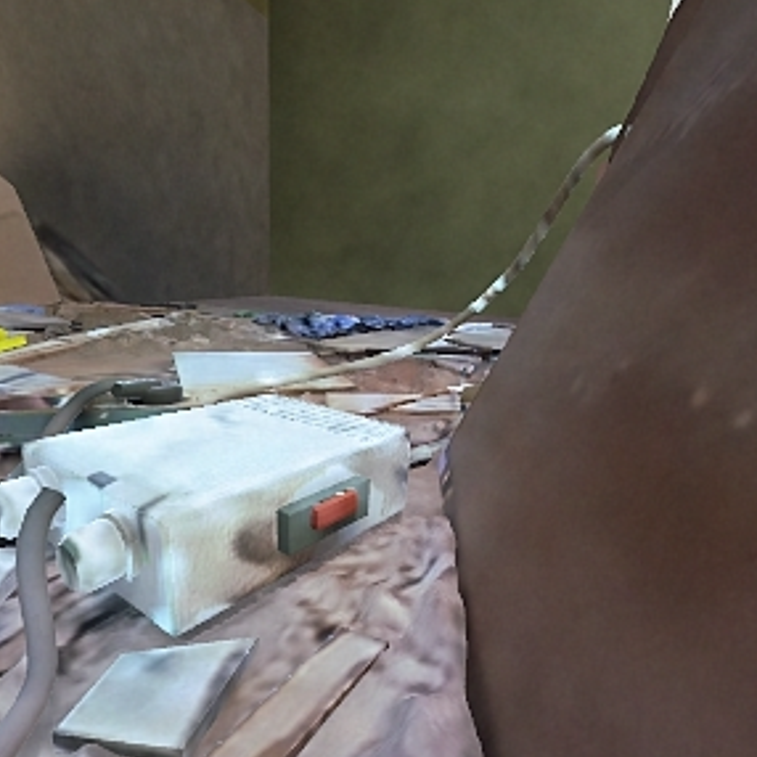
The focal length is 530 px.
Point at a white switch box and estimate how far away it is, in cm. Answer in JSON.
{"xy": [268, 498], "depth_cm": 22.7}
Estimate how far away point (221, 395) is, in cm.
38.9
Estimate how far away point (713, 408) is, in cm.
13.3
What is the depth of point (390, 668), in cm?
19.4
